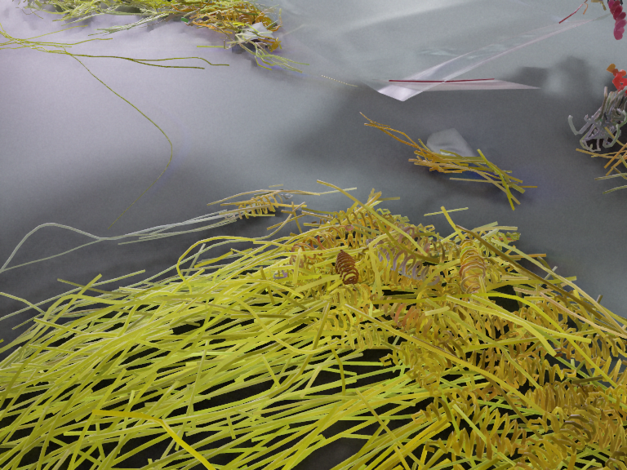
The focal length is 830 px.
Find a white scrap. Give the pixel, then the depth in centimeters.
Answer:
(446, 141), 37.3 centimeters

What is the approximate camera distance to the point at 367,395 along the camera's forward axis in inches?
10.20

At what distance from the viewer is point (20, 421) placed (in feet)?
0.813

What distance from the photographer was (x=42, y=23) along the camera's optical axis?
52.9 cm

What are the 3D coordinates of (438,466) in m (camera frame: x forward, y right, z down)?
(0.232, 0.035, 0.064)

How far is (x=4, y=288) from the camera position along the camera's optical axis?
1.032 ft

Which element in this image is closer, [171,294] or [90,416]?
[90,416]

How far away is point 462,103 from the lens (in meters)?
0.411

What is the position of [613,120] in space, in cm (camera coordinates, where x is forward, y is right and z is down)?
(37.4, 13.4, -5.1)

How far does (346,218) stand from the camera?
31.1cm

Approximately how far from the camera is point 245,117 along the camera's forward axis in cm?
41.3

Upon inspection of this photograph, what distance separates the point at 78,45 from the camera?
49.7 cm

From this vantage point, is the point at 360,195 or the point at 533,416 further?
the point at 360,195

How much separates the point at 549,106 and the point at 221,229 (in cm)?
17.5

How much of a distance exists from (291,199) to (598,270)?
4.96 inches

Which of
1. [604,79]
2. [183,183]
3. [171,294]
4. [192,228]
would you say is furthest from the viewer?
[604,79]

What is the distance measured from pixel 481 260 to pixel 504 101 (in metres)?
0.155

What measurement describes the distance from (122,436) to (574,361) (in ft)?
0.470

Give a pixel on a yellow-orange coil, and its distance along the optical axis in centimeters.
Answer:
(422, 321), 25.9 centimeters
